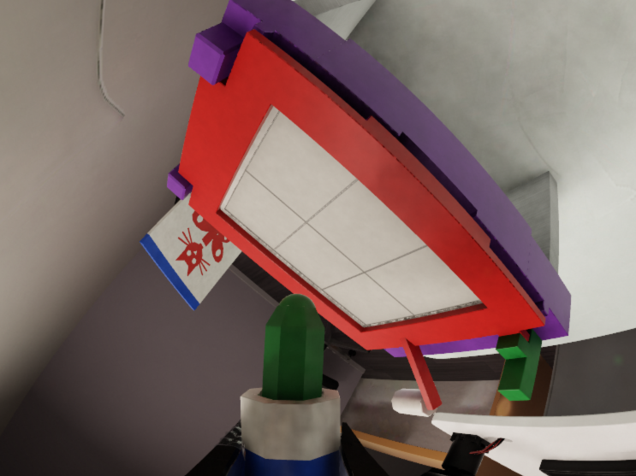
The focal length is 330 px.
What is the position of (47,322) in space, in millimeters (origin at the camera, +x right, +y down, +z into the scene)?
(-1345, 424, 1201)

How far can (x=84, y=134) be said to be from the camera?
638mm

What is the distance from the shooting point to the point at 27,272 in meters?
0.769

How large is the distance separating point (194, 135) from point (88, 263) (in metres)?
1.583

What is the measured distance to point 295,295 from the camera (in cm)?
9.4

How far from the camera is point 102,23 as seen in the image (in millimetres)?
414

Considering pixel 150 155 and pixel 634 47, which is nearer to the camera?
pixel 634 47

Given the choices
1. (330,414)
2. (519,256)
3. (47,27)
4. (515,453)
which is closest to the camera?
(330,414)

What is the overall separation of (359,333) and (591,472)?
502mm

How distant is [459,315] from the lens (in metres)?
0.134

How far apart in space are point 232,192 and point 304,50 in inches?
3.54

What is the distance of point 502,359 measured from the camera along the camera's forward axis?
1.585 m

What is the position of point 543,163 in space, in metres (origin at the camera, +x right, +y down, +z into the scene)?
(0.152, -0.050, 0.181)

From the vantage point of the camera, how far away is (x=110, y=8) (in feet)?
1.313

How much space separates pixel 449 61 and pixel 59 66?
625mm

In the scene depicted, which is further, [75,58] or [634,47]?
[75,58]

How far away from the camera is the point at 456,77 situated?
6.88 inches
